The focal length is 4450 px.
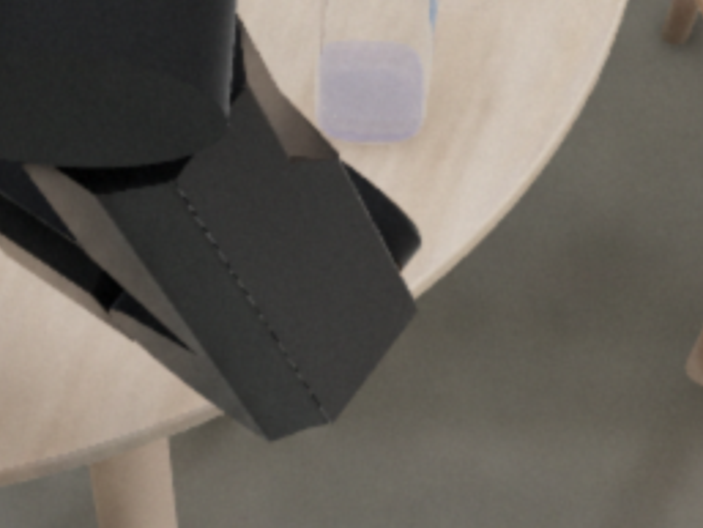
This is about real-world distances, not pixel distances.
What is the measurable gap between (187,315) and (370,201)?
0.468 feet

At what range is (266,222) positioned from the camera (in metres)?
1.686

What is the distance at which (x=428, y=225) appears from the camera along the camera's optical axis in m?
2.174

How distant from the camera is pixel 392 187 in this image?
2.189 m

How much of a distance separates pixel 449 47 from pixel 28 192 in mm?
430

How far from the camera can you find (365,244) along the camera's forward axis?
1.792m

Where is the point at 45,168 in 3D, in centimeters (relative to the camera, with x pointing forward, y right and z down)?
(161.4, -11.1, -3.5)

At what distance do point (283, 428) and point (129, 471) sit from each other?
1.624 feet

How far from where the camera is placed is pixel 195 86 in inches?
58.50

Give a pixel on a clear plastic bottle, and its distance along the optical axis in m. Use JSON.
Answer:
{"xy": [356, 25], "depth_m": 2.137}

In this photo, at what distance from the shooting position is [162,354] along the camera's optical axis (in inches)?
73.89

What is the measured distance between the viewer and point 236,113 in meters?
1.600

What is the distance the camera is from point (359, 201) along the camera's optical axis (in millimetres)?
1763

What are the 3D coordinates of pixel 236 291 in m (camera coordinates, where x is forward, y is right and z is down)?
(1.709, -0.044, 0.011)

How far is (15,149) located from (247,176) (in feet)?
0.376
